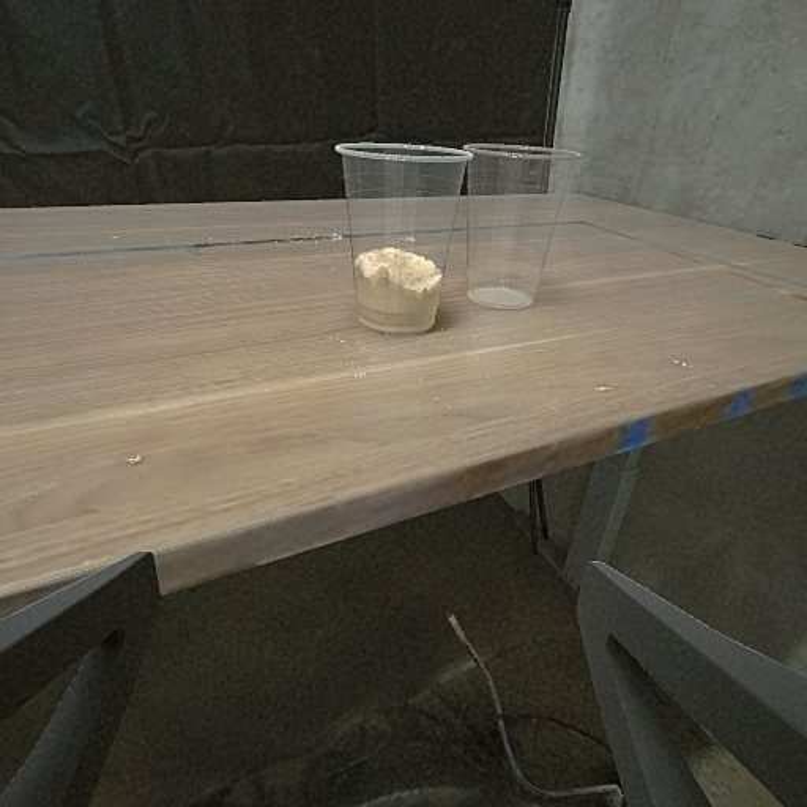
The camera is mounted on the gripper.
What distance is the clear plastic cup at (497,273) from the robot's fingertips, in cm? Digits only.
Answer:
37.5
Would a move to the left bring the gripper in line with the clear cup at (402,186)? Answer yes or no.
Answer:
no
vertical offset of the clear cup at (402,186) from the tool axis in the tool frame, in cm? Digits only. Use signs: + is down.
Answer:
-7.0
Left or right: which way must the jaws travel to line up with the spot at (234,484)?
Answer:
left
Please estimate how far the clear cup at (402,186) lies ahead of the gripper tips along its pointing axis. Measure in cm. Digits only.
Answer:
27.5
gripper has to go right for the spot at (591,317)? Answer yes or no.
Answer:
yes
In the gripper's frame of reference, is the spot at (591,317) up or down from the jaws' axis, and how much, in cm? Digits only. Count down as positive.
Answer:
3.7
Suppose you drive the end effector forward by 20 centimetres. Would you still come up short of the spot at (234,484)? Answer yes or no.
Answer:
no
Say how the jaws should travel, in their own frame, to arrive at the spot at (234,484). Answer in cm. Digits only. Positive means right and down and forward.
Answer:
[-6.8, 5.1, 11.9]
